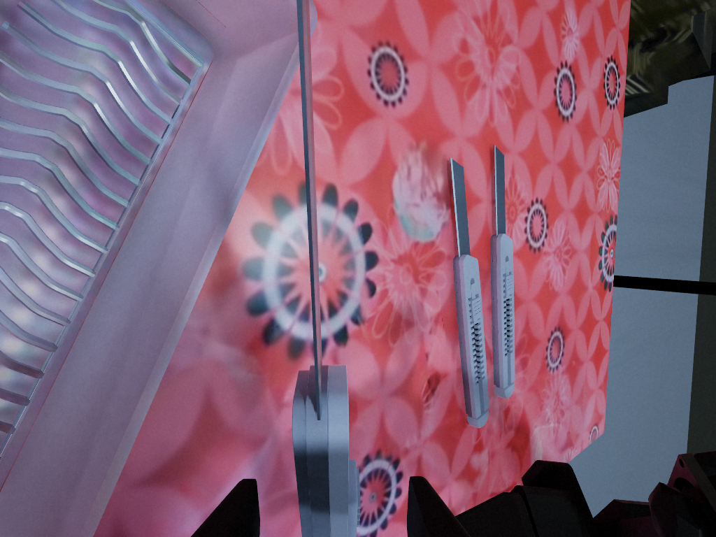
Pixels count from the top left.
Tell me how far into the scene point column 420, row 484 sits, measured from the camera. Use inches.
Roughly 3.7 inches from the viewpoint.

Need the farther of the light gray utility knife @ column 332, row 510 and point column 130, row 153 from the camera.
It would be point column 130, row 153.

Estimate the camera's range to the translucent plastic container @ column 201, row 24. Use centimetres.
The depth is 21.1 centimetres.

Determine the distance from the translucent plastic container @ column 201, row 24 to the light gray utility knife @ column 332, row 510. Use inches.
About 7.9 inches.

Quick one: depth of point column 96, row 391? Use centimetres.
Around 16.8 centimetres.

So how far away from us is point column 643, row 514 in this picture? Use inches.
Roughly 7.9 inches from the viewpoint.

